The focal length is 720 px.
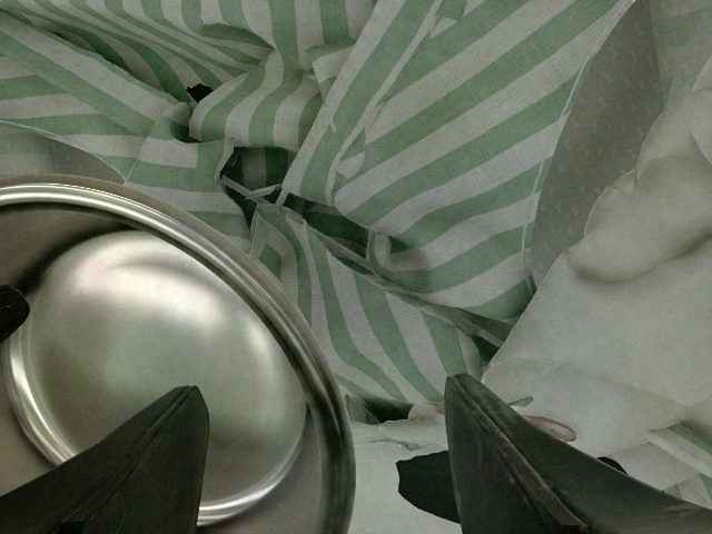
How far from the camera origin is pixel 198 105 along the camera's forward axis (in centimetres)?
26.4

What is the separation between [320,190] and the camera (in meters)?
0.245

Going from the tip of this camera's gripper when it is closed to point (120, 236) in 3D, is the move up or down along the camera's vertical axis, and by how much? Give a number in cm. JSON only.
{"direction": "up", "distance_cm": 2.8}

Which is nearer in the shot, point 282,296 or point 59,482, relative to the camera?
point 59,482

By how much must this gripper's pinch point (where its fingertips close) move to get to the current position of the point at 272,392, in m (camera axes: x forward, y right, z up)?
(0.042, -0.015, -0.011)

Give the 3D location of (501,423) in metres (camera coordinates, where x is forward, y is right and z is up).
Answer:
(0.108, 0.022, -0.024)

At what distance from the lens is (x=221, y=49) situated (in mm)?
269

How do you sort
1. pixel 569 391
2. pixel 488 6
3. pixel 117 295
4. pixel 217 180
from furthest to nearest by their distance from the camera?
pixel 217 180 → pixel 569 391 → pixel 488 6 → pixel 117 295

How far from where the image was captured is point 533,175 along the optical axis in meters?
0.216

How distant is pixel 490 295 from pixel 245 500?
3.79 inches

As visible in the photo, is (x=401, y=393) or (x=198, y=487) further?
(x=401, y=393)

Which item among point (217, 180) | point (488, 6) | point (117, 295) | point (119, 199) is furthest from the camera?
point (217, 180)

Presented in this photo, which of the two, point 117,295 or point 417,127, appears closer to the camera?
point 117,295

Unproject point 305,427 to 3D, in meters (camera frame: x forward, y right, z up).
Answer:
(0.182, -0.013, -0.041)

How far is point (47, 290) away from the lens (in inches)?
7.34

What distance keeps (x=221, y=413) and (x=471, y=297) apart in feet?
0.286

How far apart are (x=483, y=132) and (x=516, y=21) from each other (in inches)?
1.31

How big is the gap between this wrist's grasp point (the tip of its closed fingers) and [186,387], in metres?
0.027

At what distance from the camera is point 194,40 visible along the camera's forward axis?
266 mm

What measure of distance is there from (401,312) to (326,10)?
10.4 centimetres

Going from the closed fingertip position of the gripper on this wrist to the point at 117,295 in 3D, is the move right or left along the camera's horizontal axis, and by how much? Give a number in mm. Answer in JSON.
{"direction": "left", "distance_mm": 54}

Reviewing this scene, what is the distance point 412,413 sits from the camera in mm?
287

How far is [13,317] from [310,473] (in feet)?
0.268

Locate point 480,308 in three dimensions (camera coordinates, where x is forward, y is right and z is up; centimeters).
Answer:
(22.8, 3.9, -1.3)

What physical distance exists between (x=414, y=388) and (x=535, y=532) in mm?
182

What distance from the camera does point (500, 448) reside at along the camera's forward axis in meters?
0.098

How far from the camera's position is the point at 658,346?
0.202 meters
